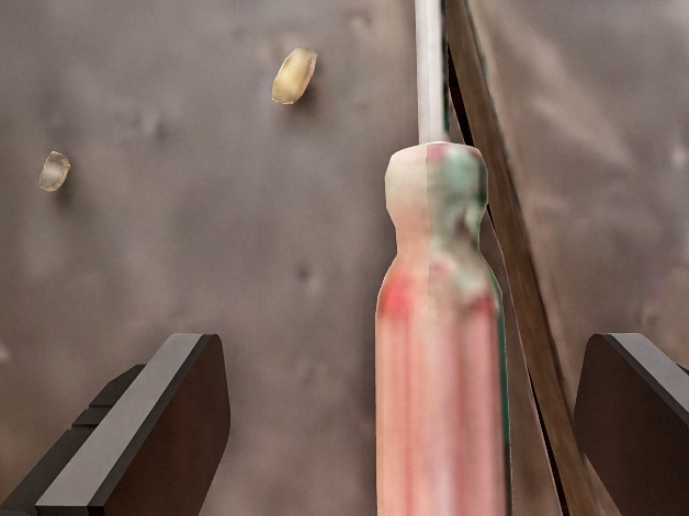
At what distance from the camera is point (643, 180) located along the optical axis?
0.10 m

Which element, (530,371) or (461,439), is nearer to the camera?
(461,439)

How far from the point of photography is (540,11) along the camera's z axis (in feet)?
0.34

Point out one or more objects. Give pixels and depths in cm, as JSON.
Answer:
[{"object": "red handled screwdriver", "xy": [470, 476], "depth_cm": 7.4}]

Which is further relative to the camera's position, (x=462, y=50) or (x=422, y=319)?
(x=462, y=50)

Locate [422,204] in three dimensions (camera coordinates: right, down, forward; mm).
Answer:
(13, -9, 80)

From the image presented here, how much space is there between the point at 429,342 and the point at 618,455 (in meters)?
0.03

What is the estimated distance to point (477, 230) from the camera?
83mm

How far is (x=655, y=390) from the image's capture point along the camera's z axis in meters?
0.06

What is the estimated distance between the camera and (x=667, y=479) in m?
0.06

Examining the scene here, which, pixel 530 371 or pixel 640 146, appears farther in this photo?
pixel 530 371

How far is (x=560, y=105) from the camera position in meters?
0.10

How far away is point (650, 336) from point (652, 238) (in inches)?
0.82

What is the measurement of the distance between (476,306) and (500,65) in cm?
5.7

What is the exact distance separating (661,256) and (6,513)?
114 millimetres

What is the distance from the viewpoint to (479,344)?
75 millimetres

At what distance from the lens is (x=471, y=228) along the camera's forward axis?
0.08m

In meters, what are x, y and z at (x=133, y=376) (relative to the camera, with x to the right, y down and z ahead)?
(-0.032, 0.018, 0.074)
